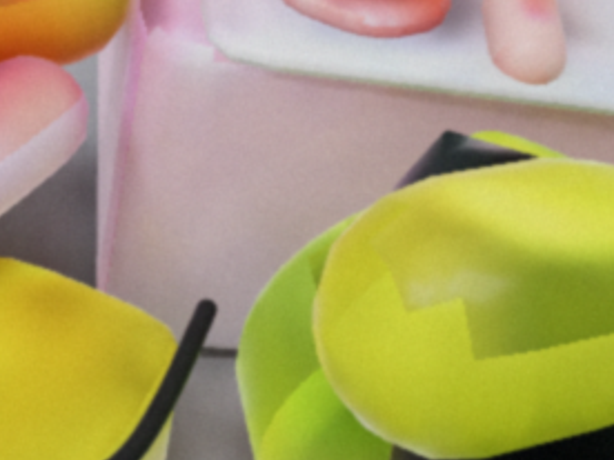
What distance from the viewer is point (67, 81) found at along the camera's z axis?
181 millimetres

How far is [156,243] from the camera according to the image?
0.650 feet

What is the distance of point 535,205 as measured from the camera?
0.339 feet

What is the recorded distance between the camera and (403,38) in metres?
0.182

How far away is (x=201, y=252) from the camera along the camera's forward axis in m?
0.199

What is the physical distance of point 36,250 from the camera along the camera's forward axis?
0.222 metres

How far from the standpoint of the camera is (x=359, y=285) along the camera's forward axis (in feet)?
0.335

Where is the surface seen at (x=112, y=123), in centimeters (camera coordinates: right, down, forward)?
(-2.5, -1.3, 20.8)

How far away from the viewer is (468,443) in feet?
0.338

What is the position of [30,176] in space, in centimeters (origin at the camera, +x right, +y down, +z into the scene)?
(-2.9, -0.6, 17.6)

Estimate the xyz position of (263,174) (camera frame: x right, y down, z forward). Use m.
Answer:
(-0.005, -0.006, 0.190)

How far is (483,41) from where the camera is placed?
0.606ft
